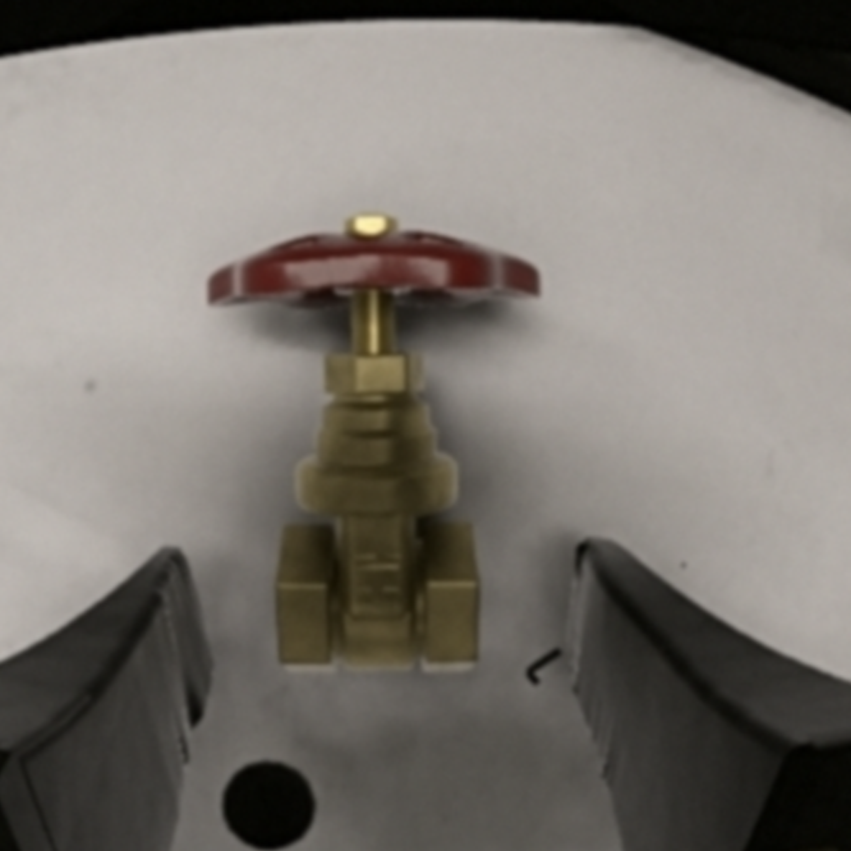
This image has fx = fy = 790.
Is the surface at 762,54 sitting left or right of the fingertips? right
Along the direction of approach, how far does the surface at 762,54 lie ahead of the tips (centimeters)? 9.6 cm
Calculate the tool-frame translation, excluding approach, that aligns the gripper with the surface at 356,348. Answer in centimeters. 0.6 cm to the left / 4.0 cm up
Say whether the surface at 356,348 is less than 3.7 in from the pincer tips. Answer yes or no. yes
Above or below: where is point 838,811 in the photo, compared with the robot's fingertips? below
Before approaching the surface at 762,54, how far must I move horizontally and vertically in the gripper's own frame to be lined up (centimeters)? 10.4 cm to the right / 10.2 cm up
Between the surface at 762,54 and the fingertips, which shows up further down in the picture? the fingertips
